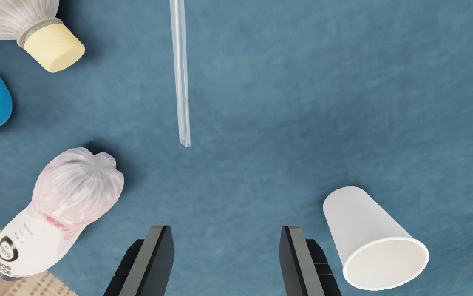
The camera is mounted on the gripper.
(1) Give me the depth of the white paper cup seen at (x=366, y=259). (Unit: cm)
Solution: 23.7 cm
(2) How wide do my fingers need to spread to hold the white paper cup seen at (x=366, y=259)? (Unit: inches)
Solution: 2.7 in
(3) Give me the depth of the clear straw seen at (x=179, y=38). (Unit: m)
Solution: 0.176 m
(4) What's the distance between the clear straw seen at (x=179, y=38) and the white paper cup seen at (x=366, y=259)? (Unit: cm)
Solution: 28.8 cm
